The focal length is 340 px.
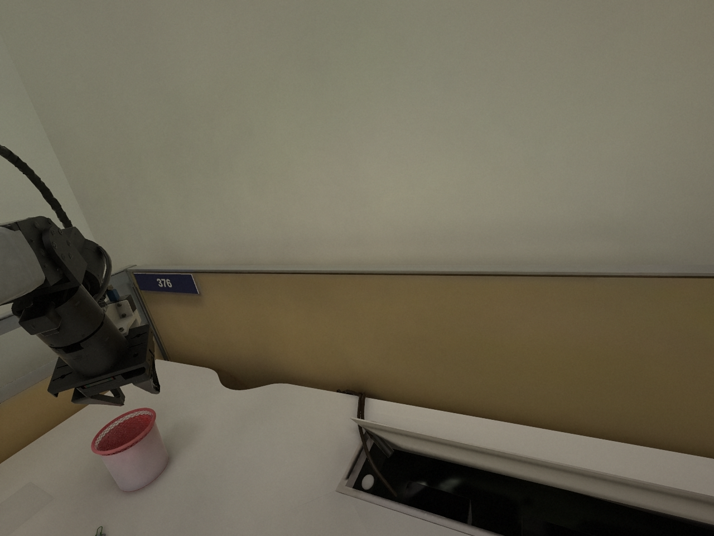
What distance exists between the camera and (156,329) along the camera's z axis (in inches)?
36.79

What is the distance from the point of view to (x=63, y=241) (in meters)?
0.32

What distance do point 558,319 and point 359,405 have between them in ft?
1.21

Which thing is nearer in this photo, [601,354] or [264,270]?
[601,354]

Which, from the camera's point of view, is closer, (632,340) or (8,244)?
(8,244)

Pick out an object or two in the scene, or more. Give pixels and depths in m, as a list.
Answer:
- pink rimmed white cup (145, 448): 0.548 m
- flat clear plastic bag (24, 497): 0.580 m

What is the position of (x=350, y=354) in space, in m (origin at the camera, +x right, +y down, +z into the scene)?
(-0.014, 0.173, 0.675)

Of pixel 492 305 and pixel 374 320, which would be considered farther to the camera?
pixel 374 320

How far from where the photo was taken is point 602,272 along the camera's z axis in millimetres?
436

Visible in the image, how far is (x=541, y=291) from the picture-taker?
1.566 feet

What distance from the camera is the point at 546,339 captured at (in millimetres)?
500

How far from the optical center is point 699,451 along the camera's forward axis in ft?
1.55

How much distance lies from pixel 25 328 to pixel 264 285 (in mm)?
408

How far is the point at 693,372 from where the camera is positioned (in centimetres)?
43.8

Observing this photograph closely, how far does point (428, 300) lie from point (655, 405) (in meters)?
0.34

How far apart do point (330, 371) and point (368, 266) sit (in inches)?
10.37

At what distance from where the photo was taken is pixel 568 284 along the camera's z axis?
45.9 cm

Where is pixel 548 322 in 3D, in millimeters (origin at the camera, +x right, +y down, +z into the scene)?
(280, 80, 490)
